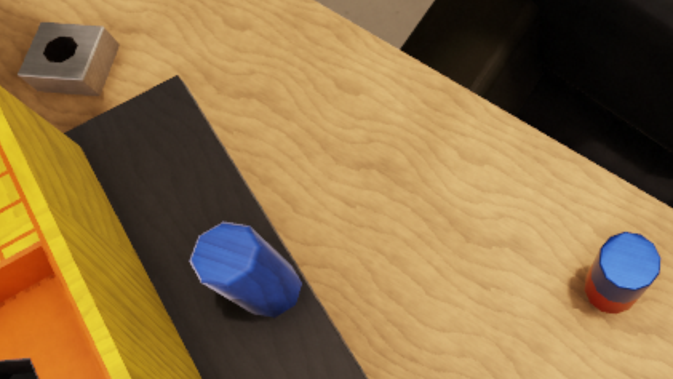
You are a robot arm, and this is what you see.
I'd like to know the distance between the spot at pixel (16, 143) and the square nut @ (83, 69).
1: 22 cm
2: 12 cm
2: 12 cm
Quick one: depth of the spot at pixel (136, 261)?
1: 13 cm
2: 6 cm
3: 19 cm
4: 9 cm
3: 19 cm
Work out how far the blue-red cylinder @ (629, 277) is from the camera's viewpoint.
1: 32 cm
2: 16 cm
2: 16 cm
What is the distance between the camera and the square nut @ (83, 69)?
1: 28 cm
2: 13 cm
1: 28 cm
